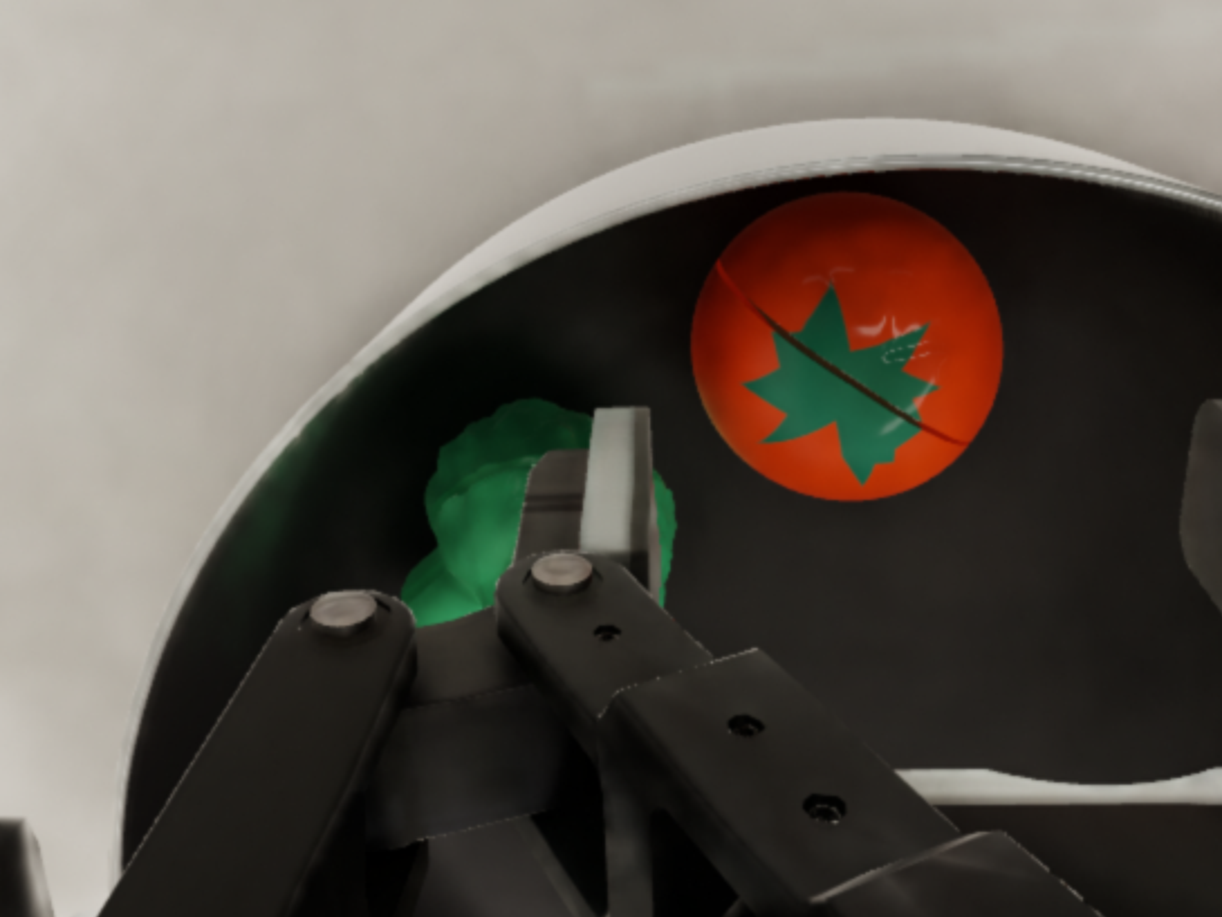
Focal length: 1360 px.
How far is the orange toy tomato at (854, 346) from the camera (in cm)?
24.8
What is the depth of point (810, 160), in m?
0.18
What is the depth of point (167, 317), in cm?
30.3
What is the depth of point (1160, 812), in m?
0.09
